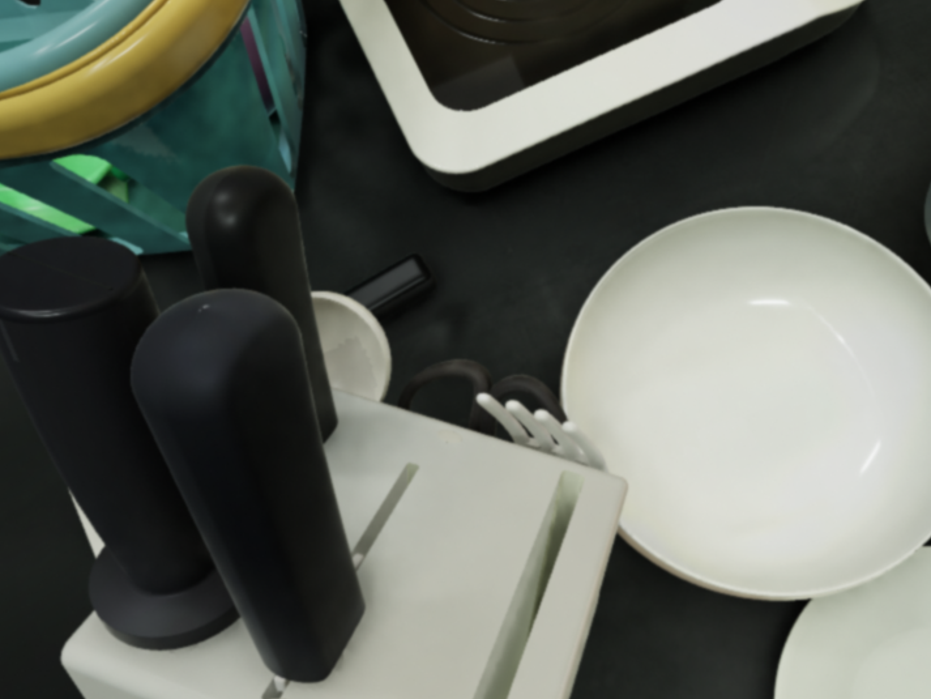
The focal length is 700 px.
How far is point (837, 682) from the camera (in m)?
0.21
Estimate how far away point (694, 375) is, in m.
0.24
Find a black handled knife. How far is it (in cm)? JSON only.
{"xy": [193, 359], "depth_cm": 6.1}
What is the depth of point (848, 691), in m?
0.21
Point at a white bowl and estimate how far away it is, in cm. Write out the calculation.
Location: (832, 439)
Opposite edges: (693, 215), (856, 586)
Size in the image = sqrt((856 - 693)^2 + (586 - 215)^2) = 405 px
Physical size: about 12.0 cm
Distance = focal length * physical size / size in the image = 700 * 12.0 / 405 = 20.7 cm
